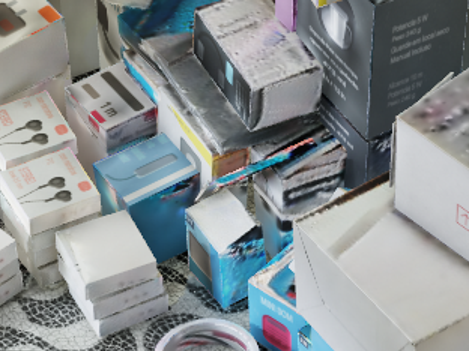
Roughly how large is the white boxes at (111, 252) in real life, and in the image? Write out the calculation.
True size ≈ 7.7 cm
Endpoints: (67, 267), (145, 241)
Apparent size = √((145 - 67)² + (267 - 241)²) = 82 px
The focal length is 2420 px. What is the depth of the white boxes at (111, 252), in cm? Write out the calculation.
Distance = focal length × true size / apparent size = 2420 × 7.7 / 82 = 227.2 cm
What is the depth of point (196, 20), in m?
2.277
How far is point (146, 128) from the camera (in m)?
2.362
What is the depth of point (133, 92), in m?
2.365
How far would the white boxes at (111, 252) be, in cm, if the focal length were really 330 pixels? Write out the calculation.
Distance = focal length × true size / apparent size = 330 × 7.7 / 82 = 31.0 cm
